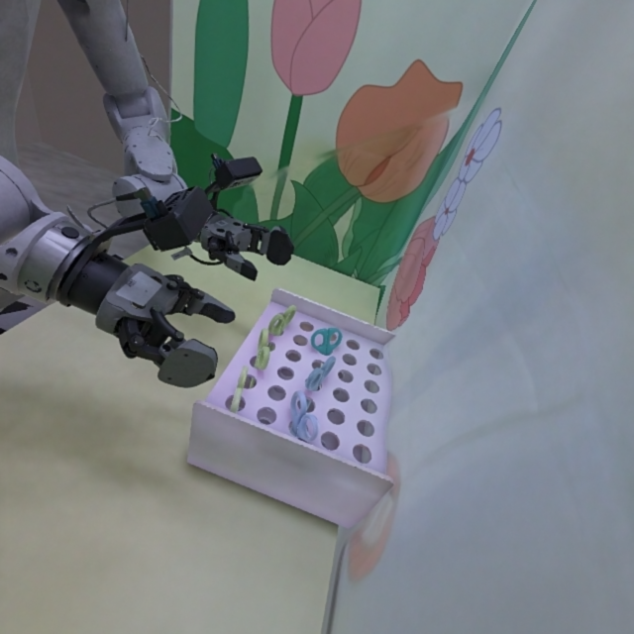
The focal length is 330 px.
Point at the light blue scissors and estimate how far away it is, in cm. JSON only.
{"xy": [299, 426], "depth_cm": 41.3}
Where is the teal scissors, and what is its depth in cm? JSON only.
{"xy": [325, 333], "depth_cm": 53.3}
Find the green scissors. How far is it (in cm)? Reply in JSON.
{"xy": [279, 326], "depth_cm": 53.6}
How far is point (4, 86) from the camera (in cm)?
42.7
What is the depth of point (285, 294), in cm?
59.3
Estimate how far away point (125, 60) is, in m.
0.608
